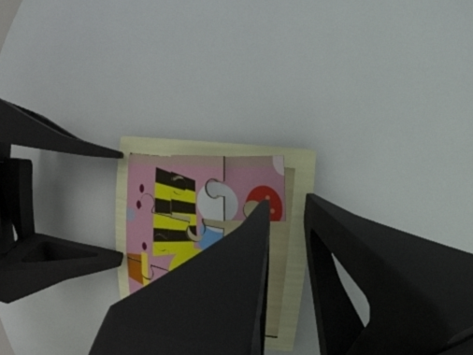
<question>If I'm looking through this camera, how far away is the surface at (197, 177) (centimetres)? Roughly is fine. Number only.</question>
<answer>11</answer>
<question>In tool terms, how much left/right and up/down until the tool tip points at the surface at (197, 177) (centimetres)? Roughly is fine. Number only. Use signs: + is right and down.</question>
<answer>-4, -1</answer>
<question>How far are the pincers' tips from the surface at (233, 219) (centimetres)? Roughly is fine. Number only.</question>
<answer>3</answer>
